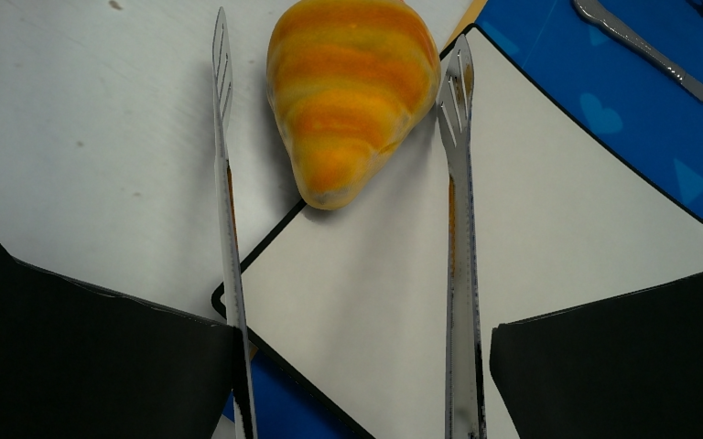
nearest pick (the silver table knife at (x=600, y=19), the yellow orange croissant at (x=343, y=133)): the yellow orange croissant
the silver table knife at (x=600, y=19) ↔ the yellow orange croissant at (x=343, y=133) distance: 27.1 centimeters
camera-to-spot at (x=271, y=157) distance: 20.5 centimeters
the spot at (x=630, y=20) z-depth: 33.0 centimeters
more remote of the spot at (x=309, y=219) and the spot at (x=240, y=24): the spot at (x=240, y=24)
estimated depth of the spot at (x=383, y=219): 19.8 centimeters
